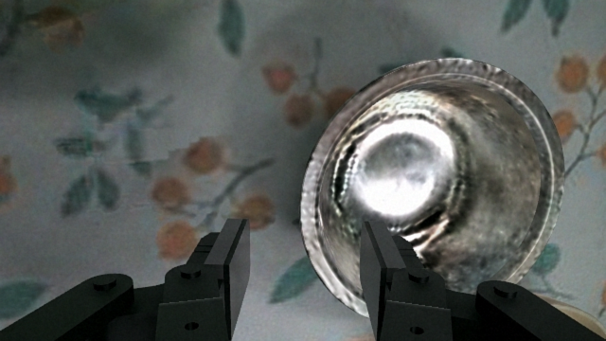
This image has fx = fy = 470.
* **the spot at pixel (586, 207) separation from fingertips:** 23.3 centimetres
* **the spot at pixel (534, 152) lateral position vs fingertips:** 11.1 centimetres right
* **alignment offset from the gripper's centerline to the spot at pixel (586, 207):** 17.9 centimetres right, 3.4 centimetres down
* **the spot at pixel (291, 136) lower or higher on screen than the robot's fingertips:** higher
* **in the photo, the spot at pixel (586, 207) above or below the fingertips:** above
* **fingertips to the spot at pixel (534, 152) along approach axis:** 8.3 centimetres
